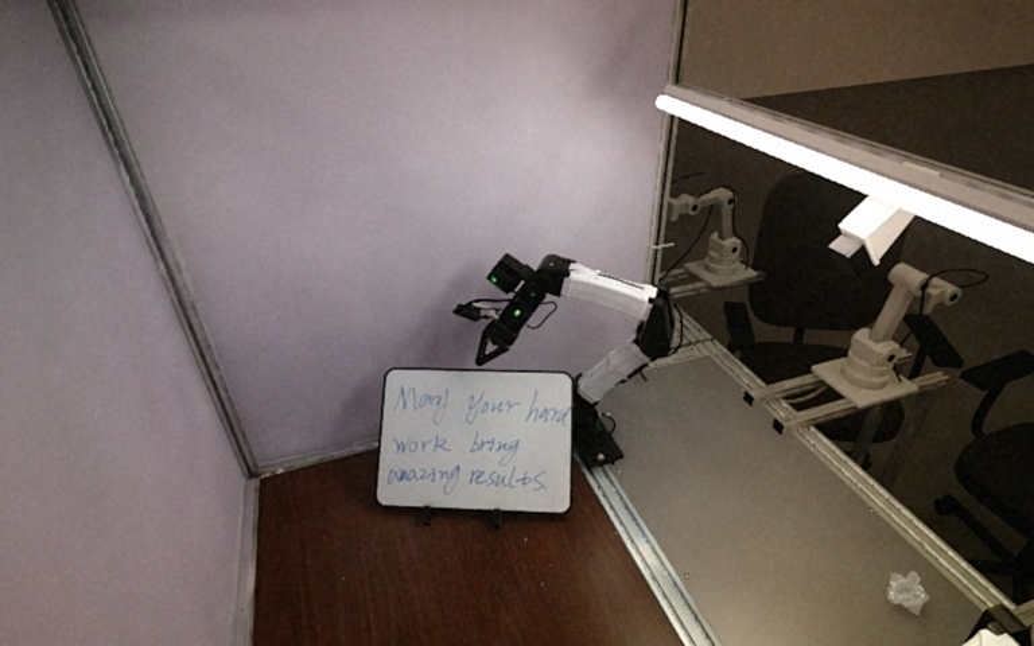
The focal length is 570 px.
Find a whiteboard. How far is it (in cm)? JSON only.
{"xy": [482, 443], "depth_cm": 122.6}
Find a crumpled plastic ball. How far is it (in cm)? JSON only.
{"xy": [909, 588], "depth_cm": 99.4}
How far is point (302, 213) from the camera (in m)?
1.12
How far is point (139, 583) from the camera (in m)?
0.73
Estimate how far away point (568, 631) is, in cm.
100.3
